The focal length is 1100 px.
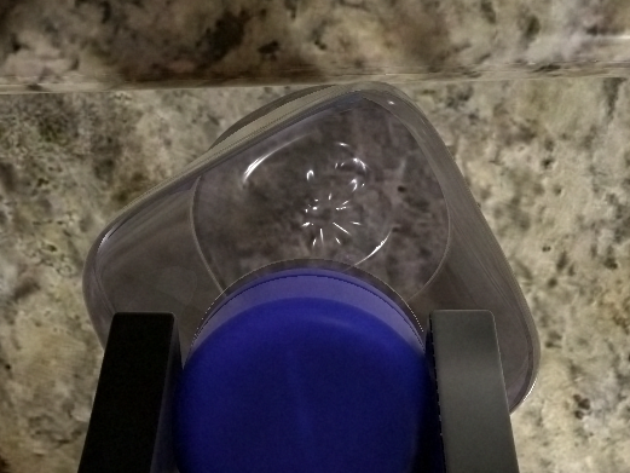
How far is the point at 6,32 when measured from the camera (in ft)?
1.018

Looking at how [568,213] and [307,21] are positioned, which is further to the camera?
[568,213]

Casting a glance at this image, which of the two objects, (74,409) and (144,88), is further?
(74,409)

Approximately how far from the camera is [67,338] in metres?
0.442

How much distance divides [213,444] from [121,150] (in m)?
0.324

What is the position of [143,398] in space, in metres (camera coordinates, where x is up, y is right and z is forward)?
(-0.017, -0.018, 0.113)

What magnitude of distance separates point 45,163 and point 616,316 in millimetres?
235

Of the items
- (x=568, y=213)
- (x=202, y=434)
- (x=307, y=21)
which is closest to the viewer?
(x=202, y=434)

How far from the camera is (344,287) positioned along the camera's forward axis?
12.7cm

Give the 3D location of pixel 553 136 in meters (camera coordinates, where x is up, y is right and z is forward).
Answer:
(0.039, 0.093, 0.430)

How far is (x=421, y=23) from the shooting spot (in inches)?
12.18

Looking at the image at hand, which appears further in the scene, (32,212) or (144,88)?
(32,212)

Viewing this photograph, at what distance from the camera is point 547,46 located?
0.312 meters

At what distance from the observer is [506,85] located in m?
0.427

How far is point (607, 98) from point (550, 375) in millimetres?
113

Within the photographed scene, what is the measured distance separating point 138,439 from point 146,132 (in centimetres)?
33.1

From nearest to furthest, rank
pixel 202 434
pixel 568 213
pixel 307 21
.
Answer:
pixel 202 434 → pixel 307 21 → pixel 568 213

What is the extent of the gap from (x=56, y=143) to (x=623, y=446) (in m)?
0.260

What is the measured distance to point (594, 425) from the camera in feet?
1.466

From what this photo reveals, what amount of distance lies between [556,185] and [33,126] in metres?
0.206

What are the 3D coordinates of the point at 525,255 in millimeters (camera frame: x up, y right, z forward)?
(-8, 84, 437)

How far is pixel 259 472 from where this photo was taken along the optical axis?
0.120 meters

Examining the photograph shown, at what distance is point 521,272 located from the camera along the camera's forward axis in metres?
0.438
